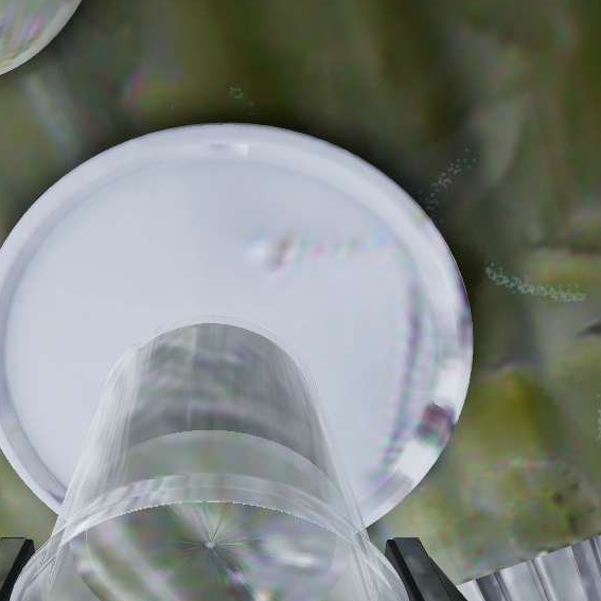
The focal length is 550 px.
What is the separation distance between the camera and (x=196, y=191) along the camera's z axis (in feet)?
0.502

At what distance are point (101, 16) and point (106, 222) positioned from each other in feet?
0.163

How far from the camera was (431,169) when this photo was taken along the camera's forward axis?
174 mm

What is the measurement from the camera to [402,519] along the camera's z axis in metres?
0.219

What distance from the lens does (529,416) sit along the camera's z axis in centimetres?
20.9

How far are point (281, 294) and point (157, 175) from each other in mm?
48

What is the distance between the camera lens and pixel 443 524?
0.223m

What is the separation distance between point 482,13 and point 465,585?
0.692 ft

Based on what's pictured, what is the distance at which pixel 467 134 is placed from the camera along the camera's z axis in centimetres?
17.3

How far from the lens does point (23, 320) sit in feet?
0.512

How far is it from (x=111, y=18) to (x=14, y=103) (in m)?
0.034

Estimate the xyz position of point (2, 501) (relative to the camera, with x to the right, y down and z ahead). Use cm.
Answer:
(-11.6, 7.8, 19.0)

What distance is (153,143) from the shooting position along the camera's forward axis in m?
0.143

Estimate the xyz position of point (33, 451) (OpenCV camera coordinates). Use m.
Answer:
(-0.091, 0.051, 0.170)

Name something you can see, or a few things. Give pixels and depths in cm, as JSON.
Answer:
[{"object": "clear cup", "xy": [204, 461], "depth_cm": 8.3}]
